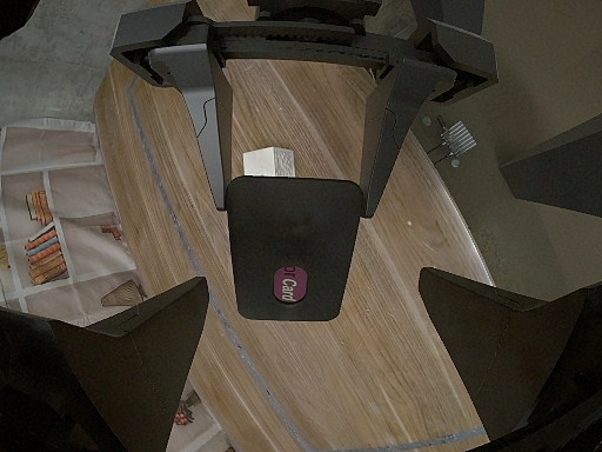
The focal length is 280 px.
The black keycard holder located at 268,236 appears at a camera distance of 14 cm.
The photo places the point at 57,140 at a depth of 65 cm.
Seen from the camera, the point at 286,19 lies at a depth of 12 cm.
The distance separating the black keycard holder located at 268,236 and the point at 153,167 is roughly 58 cm.
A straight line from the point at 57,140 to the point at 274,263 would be 97 cm long.
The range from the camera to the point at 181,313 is 8 cm.
